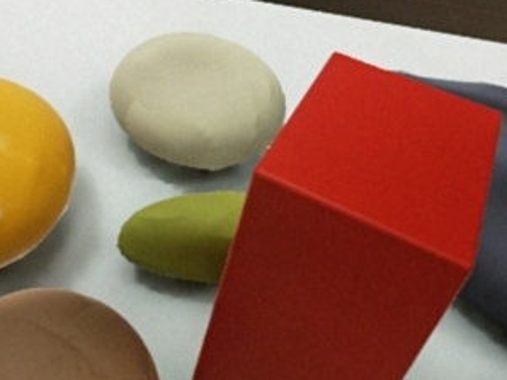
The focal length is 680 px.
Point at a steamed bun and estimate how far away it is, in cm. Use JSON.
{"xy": [215, 89], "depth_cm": 23.0}
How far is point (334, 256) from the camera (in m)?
0.112
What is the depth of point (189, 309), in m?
0.199
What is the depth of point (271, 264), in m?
0.120
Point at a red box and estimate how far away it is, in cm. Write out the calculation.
Position in the image: (388, 157)
Edge pixels: (231, 247), (446, 311)
Size in the image = √((446 − 231)² + (311 − 247)²) = 224 px
Physical size ≈ 3.6 cm
Distance = focal length × physical size ÷ size in the image = 680 × 3.6 ÷ 224 = 10.9 cm
